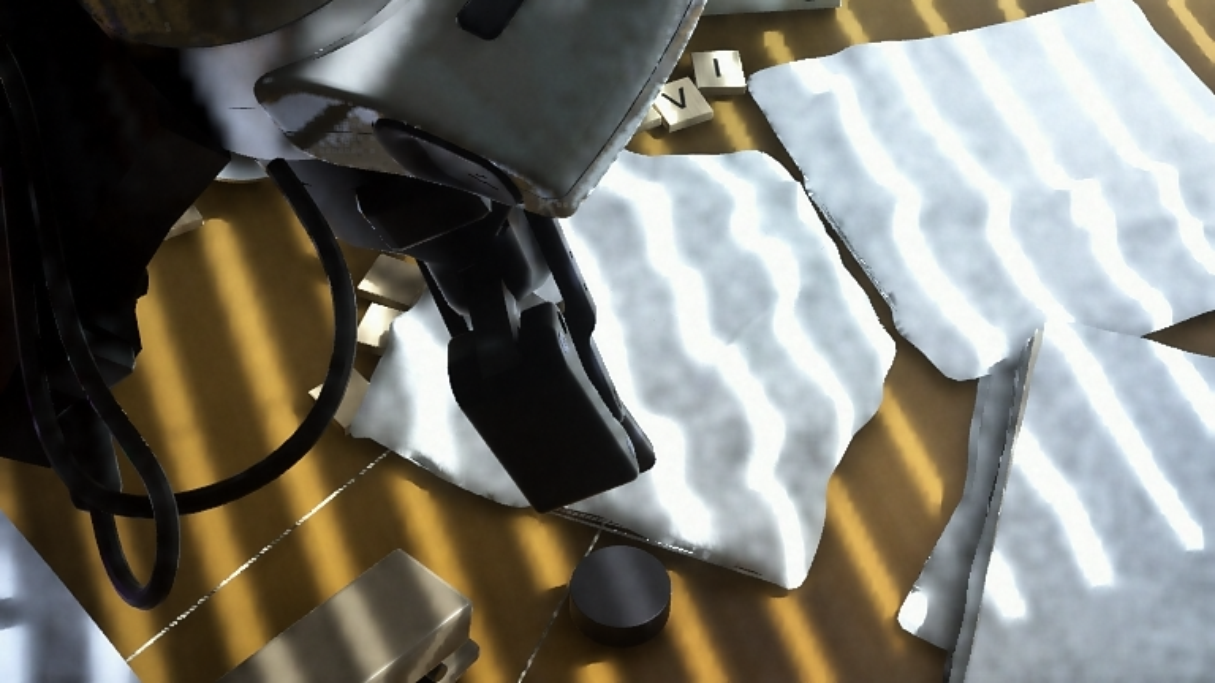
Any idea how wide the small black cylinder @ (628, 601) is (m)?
0.030
